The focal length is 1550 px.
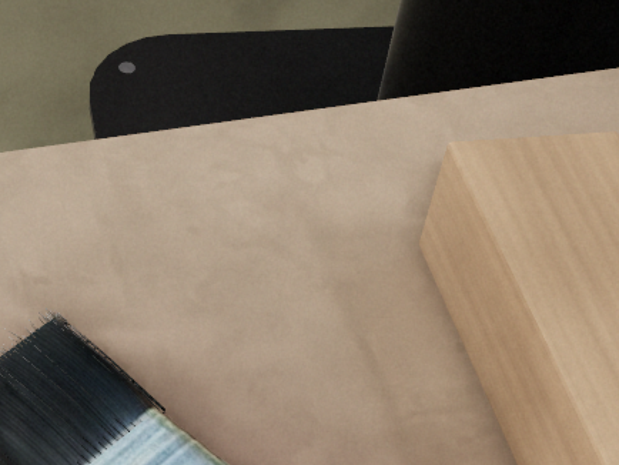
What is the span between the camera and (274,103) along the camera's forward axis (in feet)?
3.789

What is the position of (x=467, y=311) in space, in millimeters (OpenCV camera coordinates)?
(39, 20, 387)

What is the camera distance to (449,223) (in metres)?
0.391

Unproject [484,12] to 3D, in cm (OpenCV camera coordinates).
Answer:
(9.5, -11.9, 86.4)

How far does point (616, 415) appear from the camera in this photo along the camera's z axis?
0.335 meters

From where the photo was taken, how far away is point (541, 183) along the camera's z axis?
1.249 ft

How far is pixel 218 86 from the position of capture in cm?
116.0

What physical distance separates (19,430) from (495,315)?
11.5 centimetres

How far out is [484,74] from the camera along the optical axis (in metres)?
0.890

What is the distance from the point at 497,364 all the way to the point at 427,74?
56.1 cm

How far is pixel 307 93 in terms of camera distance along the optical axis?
1.167 metres

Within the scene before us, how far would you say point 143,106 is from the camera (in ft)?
3.721

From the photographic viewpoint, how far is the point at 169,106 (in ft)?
3.733

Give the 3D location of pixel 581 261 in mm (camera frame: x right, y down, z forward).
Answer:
(63, 7, 365)
